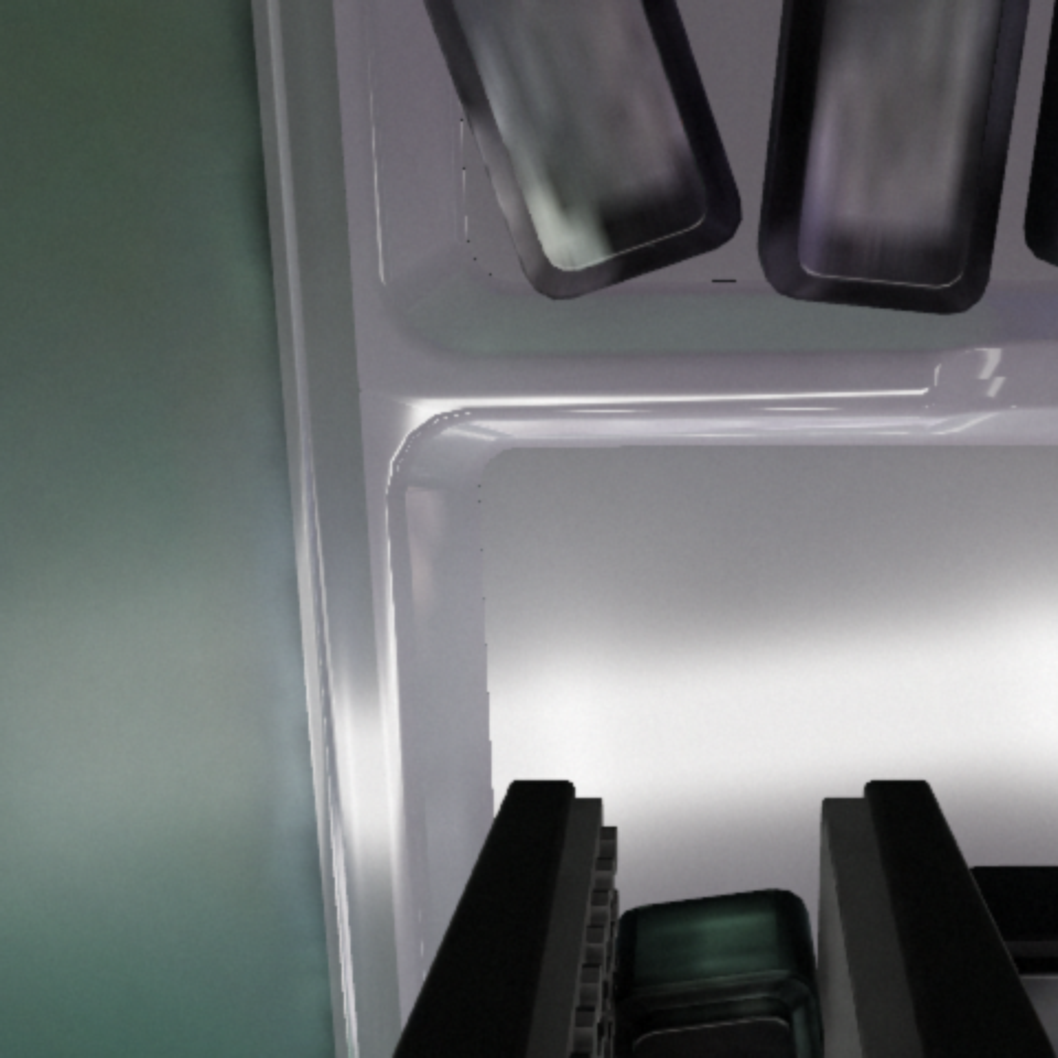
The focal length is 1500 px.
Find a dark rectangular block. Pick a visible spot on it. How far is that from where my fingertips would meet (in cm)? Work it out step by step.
Where the fingertips would meet: pixel (719, 938), depth ≈ 10.4 cm
Dark rectangular block: pixel (858, 153), depth ≈ 9.1 cm
Forward = object depth - fingertip depth = 9.1 - 10.4 = -1.3 cm
Right of the fingertips ≈ 0.8 cm
Down from the fingertips ≈ -5.1 cm
Total distance = √(forward² + right² + down²) = √((-1.3)² + 0.8² + (-5.1)²) = 5.3 cm
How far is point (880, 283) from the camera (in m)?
0.093
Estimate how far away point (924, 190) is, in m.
0.091
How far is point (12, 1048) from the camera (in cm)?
13.1
